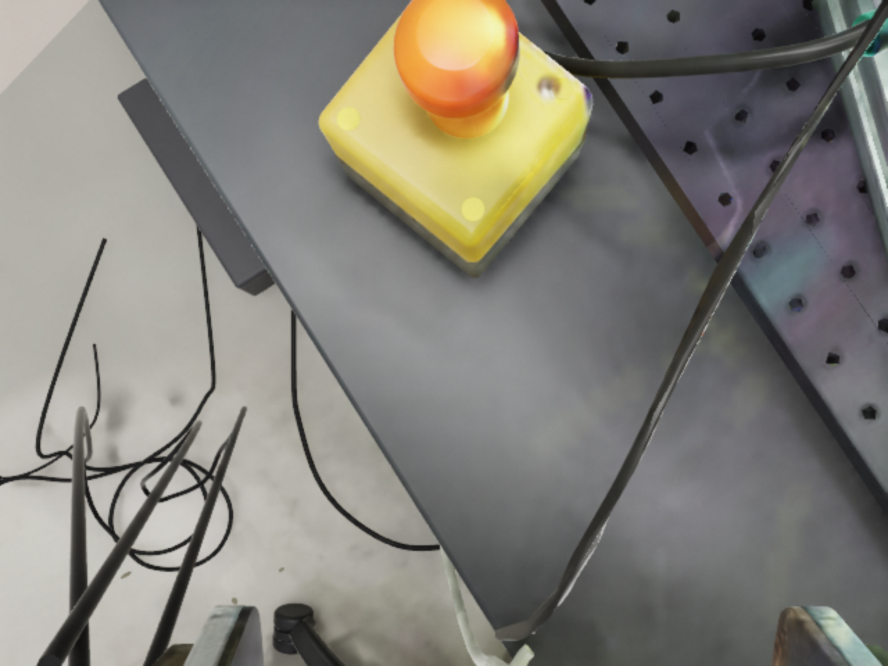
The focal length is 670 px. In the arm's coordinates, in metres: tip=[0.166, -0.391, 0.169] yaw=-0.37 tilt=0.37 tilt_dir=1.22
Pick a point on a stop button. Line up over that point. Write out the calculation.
Stop button: at (459, 115)
Where the gripper would land: (477, 487)
Gap right in the picture ≈ -0.008 m
Gap up in the picture ≈ 0.123 m
Picture right, in the arm's axes = (cos(yaw), sin(yaw)) = (cos(-0.37), sin(-0.37)) = (0.932, -0.362)
Picture up, in the arm's axes = (-sin(yaw), cos(yaw)) = (0.362, 0.932)
Move = gap right × picture right + gap up × picture up = -0.008 × (0.932, -0.362) + 0.123 × (0.362, 0.932) = (0.037, 0.118) m
New position = tip + move = (0.166, -0.391) + (0.037, 0.118) = (0.203, -0.273) m
Distance to move = √(0.037² + 0.118²) = 0.124 m
Lined up before the move (within 0.02 m)? 0.124 ≥ 0.02, so no
